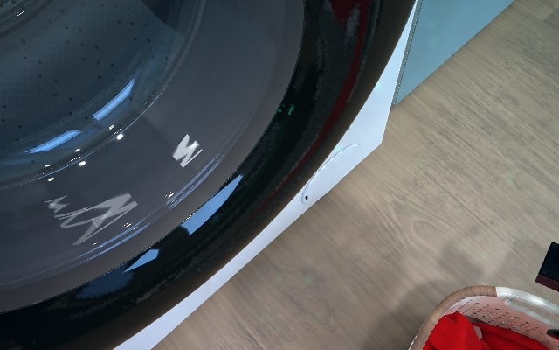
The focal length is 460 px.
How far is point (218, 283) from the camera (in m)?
0.637
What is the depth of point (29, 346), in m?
0.323
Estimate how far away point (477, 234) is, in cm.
67.2
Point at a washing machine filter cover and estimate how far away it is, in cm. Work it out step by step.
Position in the image: (338, 169)
Opposite edges: (303, 202), (358, 146)
Size in the image = sqrt((358 - 303)**2 + (202 - 146)**2) = 78 px
Real size ~ 10.8 cm
Depth = focal length * real size / size in the image = 460 * 10.8 / 78 = 63.7 cm
